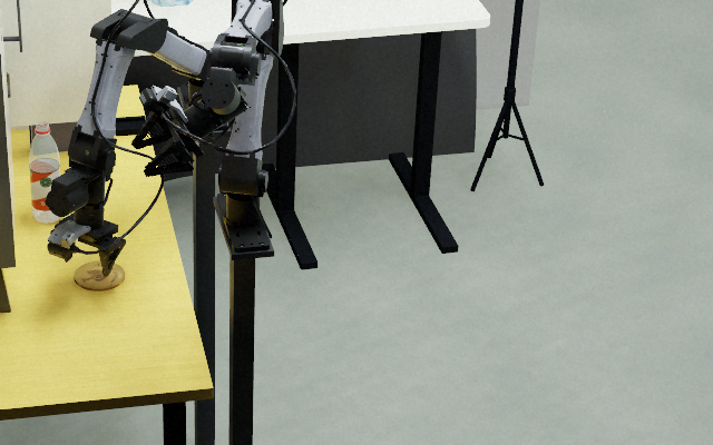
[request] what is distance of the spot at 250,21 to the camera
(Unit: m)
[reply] Somewhere near 3.06 m.
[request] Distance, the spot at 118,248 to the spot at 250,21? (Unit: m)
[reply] That's roughly 0.60 m.
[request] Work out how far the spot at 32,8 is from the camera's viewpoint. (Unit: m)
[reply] Roughly 3.59 m from the viewpoint.
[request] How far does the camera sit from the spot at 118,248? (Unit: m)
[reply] I'd say 3.40 m.
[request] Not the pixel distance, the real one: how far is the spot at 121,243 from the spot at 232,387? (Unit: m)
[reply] About 0.37 m.
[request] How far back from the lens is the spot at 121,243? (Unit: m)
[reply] Roughly 3.40 m from the viewpoint.
